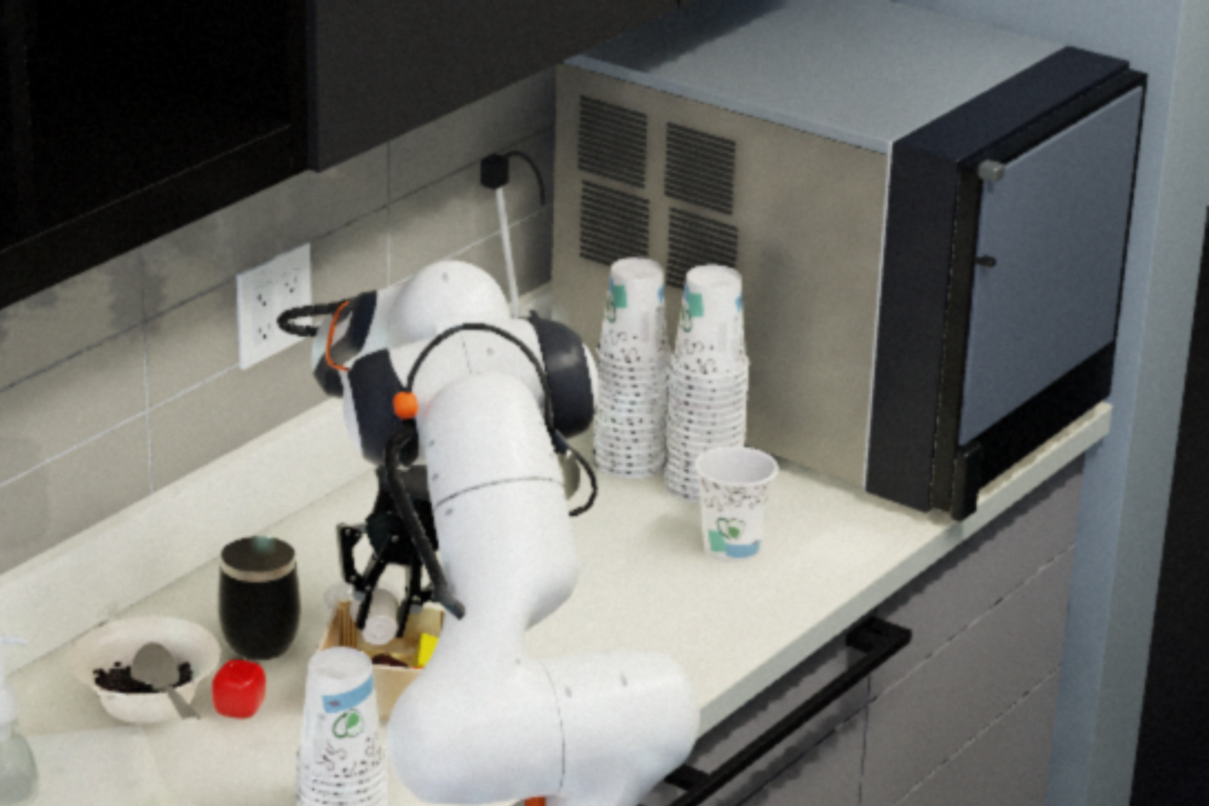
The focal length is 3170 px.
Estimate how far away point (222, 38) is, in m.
2.854
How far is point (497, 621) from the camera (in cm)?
252.4
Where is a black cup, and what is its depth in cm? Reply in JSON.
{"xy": [262, 581], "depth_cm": 323.7}
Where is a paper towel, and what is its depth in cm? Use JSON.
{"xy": [74, 776], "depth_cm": 309.7}
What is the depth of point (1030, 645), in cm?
393.4
